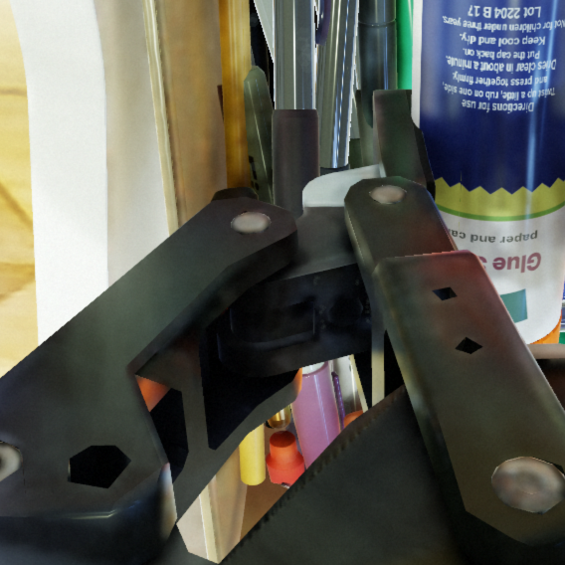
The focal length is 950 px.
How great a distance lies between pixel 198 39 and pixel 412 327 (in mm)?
156

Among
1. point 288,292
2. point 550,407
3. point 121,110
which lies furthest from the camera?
point 121,110

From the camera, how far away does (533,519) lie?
7.3 cm

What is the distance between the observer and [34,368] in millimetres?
99

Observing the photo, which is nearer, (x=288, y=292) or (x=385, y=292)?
(x=385, y=292)

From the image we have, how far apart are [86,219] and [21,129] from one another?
50.8cm

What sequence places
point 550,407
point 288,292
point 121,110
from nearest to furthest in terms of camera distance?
1. point 550,407
2. point 288,292
3. point 121,110

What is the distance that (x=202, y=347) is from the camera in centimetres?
12.4

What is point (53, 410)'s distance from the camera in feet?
0.306

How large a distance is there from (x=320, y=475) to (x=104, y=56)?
120mm

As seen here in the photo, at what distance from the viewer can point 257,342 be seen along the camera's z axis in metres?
0.128

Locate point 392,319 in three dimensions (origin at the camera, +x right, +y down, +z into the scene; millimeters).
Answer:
(11, 4, 98)

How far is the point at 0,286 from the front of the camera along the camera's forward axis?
743 millimetres

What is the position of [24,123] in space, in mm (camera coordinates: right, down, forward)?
(-184, -113, 678)

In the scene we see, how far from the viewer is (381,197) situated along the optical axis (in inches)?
4.92

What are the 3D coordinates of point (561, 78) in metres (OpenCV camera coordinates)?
(0.041, -0.030, 0.136)

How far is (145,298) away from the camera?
0.109 m

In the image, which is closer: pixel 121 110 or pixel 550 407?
pixel 550 407

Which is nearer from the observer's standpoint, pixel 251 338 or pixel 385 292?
pixel 385 292

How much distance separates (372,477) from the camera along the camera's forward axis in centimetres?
8.8

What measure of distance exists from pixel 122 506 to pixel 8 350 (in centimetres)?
71.7

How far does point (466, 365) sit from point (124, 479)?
3.2cm
